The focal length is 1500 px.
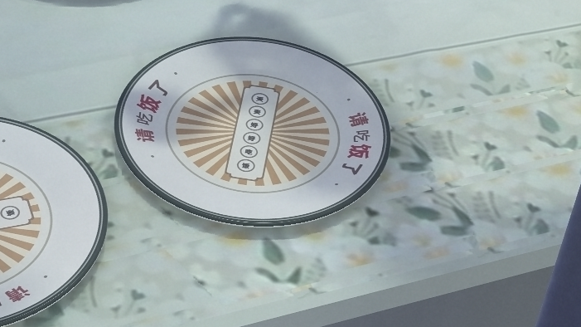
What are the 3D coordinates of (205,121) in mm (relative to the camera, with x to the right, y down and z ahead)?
(-56, -28, 989)

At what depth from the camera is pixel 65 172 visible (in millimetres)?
937

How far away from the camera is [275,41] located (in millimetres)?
1045

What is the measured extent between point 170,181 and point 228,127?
6.8 centimetres

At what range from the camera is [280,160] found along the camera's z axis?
0.97 m

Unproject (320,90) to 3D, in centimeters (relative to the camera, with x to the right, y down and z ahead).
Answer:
(2.0, -5.0, 102.1)

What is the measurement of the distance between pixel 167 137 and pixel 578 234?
16.31 inches

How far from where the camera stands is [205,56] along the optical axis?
103.0cm

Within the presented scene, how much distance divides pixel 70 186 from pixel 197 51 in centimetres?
15.4

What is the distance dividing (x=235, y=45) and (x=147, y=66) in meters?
0.07

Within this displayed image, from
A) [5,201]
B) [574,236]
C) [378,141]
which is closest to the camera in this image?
[574,236]

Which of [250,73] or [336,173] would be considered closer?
[336,173]

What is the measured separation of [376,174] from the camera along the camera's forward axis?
95.8 centimetres

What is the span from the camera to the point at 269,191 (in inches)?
37.32

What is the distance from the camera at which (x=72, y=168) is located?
3.081 feet

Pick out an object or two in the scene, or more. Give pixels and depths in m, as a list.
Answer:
- orange sunburst plate (190, 106): 0.998 m

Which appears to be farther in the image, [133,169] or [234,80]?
[234,80]

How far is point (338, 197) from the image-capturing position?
94.1 cm
